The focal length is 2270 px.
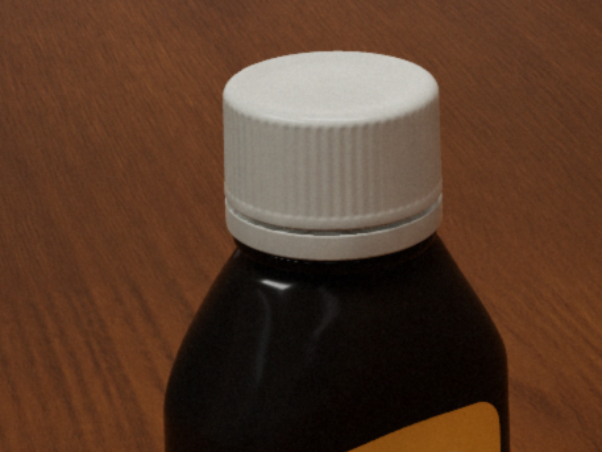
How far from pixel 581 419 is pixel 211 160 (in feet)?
0.563

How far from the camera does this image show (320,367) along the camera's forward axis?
30.1 centimetres

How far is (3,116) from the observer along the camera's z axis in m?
0.629

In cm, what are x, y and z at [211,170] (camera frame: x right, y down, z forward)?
(-2.3, -1.4, 58.6)

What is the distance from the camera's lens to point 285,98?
0.986ft

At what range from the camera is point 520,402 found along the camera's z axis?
0.459 metres

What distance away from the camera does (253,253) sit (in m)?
0.305

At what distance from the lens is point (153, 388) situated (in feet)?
1.545

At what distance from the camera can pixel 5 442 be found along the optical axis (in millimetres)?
451

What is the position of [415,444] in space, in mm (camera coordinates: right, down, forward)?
(16, 30, 313)

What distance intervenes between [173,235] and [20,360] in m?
0.073

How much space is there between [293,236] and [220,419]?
0.088ft

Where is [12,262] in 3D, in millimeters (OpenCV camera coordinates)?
(-67, 9, 534)

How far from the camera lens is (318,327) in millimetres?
301

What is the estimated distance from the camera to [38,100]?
64.0cm
